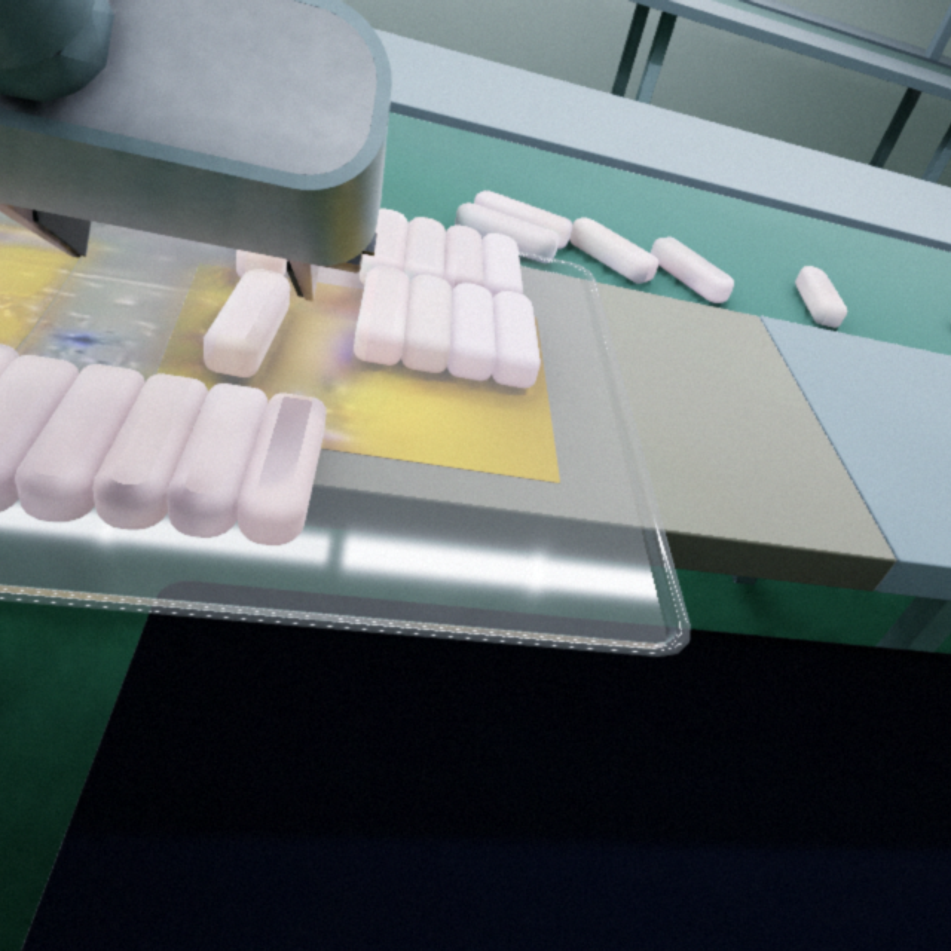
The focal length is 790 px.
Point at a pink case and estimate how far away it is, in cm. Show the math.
Position in the image: (281, 473)
Endpoints: (249, 463), (314, 477)
Size in pixels = sqrt((314 - 249)**2 + (477 - 463)**2) = 66 px
Real size ~ 3.1 cm
Depth = focal length * real size / size in pixels = 790 * 3.1 / 66 = 37.1 cm
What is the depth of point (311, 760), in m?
0.614
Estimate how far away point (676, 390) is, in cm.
60.0
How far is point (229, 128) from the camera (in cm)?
18.6
